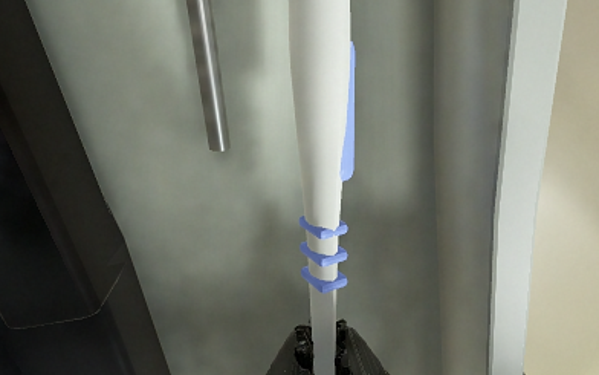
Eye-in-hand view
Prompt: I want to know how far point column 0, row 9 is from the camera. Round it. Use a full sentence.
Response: The distance between the lens and point column 0, row 9 is 3 inches.

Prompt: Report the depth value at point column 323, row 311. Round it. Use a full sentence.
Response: Measured from the camera, point column 323, row 311 is 3 inches away.

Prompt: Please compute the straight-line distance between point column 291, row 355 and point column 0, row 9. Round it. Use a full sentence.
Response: As the crow flies, point column 291, row 355 to point column 0, row 9 is 3 inches.

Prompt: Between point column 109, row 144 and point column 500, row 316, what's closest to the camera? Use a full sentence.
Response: Looking at point column 109, row 144 and point column 500, row 316, what sits nearer the lens is point column 500, row 316.

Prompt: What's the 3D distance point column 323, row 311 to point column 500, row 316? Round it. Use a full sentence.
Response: In the real scene, point column 323, row 311 and point column 500, row 316 are separated by 1 inch, point to point.

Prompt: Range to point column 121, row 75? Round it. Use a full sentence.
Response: The camera sees point column 121, row 75 at a depth of 3 inches.

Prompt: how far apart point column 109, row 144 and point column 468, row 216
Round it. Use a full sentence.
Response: The distance from point column 109, row 144 to point column 468, row 216 is 3 inches.

